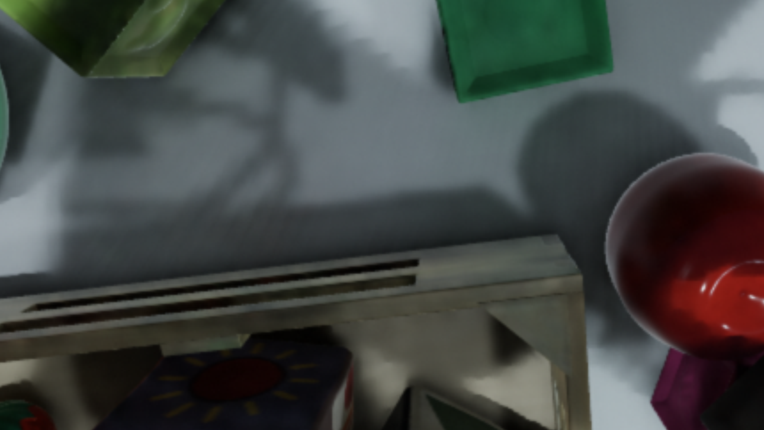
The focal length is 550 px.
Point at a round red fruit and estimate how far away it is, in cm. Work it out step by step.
Pixel: (718, 294)
Endpoints: (668, 346), (756, 169)
Apparent size = √((756 − 668)² + (346 − 169)²) = 198 px
Real size ≈ 7.1 cm
Depth = focal length × real size / apparent size = 550 × 7.1 / 198 = 19.7 cm
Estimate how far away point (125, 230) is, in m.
0.253
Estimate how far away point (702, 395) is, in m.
0.243
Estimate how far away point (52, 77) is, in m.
0.234
